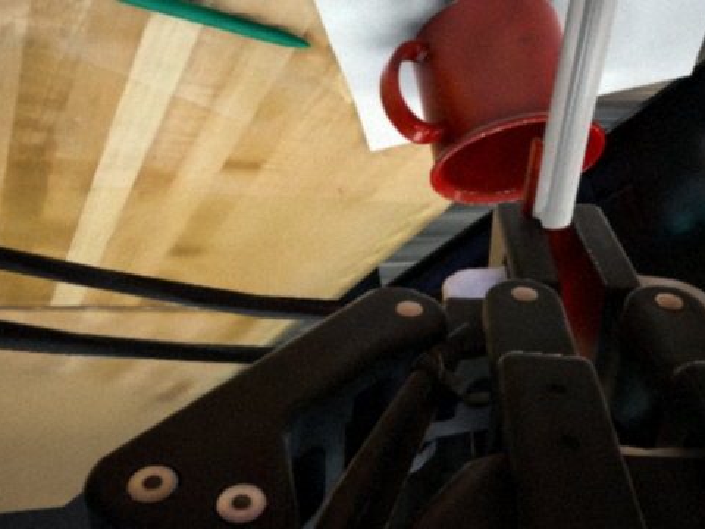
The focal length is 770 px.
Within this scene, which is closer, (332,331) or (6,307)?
(332,331)

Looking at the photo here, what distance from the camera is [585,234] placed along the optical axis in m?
0.144

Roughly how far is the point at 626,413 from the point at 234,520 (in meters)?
0.072

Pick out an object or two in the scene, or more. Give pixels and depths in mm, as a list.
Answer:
- green pen (201,13): 365 mm

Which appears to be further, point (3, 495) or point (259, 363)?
point (3, 495)

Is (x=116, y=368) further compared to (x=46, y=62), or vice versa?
(x=116, y=368)

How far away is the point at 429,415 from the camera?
0.328 feet

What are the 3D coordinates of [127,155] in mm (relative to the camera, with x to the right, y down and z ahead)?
(-141, -68, 481)

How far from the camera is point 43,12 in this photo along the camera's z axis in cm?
35.6

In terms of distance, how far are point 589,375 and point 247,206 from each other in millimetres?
496

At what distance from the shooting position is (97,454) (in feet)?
4.663

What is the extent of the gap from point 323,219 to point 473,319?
49.9cm

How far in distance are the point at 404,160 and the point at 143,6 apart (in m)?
0.240

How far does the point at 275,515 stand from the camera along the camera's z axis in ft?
0.259

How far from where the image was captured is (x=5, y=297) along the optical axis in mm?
663

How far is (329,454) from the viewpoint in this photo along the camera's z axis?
102 mm

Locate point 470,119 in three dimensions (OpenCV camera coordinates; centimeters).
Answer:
(5.6, -6.9, 36.7)

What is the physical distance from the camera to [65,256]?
0.605m
